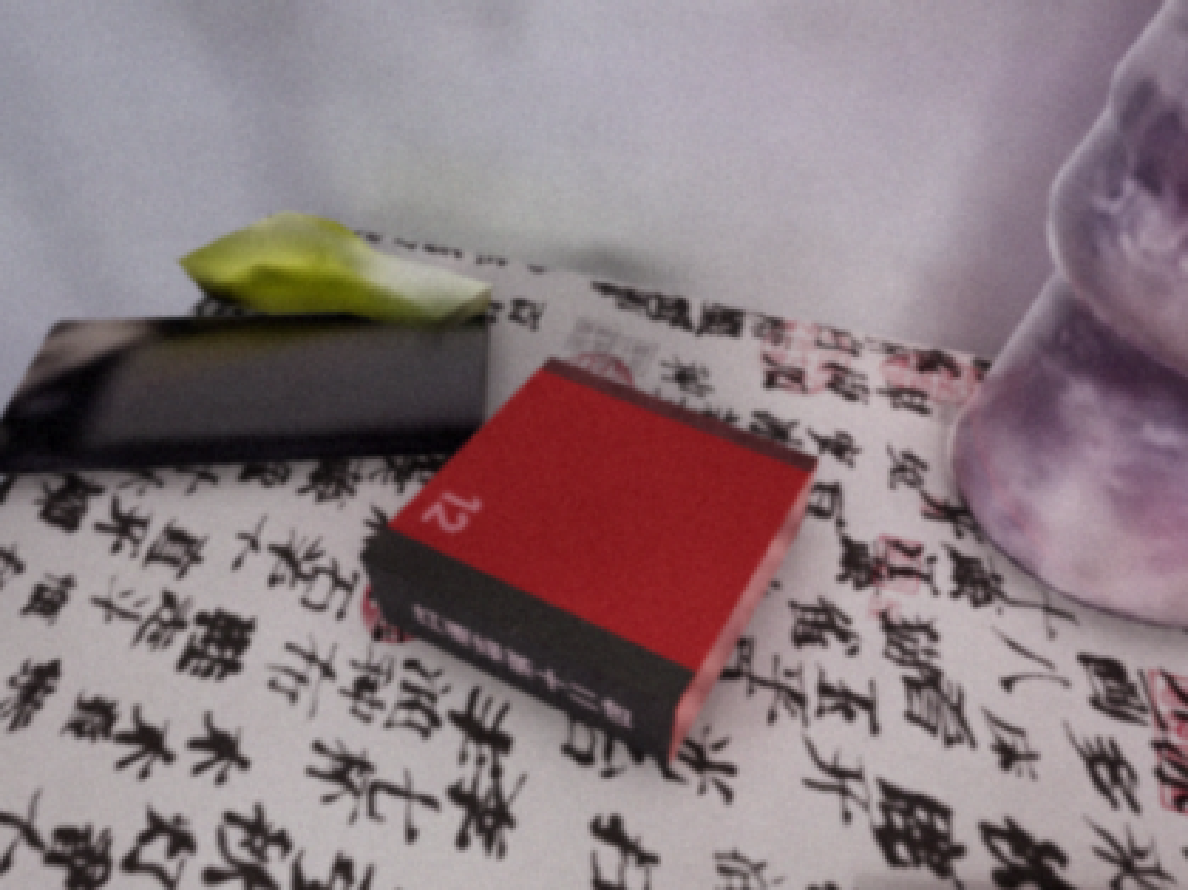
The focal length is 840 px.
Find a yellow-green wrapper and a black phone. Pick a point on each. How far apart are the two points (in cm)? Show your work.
Yellow-green wrapper: at (432, 301), depth ≈ 32.5 cm
Black phone: at (114, 378), depth ≈ 30.8 cm
Difference across the image ≈ 11.7 cm
Depth difference = 32.5 - 30.8 = 1.7 cm
Straight-line distance = √(difference across the image² + depth difference²) = √(11.7² + 1.7²) = 11.8 cm
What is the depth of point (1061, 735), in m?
0.241
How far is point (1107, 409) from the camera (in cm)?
23.0
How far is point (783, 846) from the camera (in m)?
0.218
